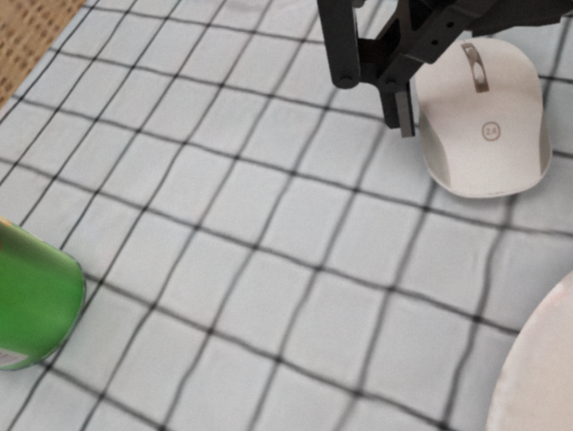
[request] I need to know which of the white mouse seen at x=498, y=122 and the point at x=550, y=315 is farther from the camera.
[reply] The white mouse seen at x=498, y=122
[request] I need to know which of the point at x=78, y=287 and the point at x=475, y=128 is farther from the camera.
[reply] The point at x=78, y=287
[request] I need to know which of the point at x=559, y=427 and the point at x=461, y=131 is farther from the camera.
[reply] The point at x=461, y=131
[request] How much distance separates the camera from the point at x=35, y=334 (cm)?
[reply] 25.1 centimetres
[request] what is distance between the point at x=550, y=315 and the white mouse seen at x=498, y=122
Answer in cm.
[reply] 8.8 centimetres
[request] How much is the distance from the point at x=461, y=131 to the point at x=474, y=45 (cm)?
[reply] 6.7 centimetres
